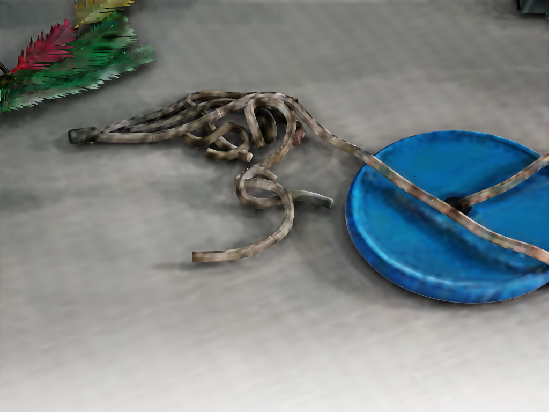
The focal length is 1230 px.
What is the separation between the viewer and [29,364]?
0.511m

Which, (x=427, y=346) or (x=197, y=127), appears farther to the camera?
(x=197, y=127)

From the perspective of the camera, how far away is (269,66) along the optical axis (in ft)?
2.132

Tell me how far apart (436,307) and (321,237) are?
0.065 meters

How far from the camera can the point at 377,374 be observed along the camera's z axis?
50.0 cm

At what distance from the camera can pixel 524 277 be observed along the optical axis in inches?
20.66

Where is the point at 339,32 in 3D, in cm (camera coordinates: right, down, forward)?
(3.6, -9.4, 67.0)

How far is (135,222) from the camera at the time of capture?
0.569m

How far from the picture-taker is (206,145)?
60.0cm

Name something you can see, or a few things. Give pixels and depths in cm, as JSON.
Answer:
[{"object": "tangled brown rope", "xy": [192, 126], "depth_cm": 60.3}]

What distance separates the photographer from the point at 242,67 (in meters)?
0.650

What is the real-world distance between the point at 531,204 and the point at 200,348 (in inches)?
6.53

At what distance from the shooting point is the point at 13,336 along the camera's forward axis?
52.2cm

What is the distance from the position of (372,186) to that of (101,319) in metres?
0.140

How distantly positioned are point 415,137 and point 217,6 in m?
0.161

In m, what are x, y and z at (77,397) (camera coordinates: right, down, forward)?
(-0.080, 0.078, 0.498)

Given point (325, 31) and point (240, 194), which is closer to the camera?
point (240, 194)

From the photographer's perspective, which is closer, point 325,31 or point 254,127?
point 254,127
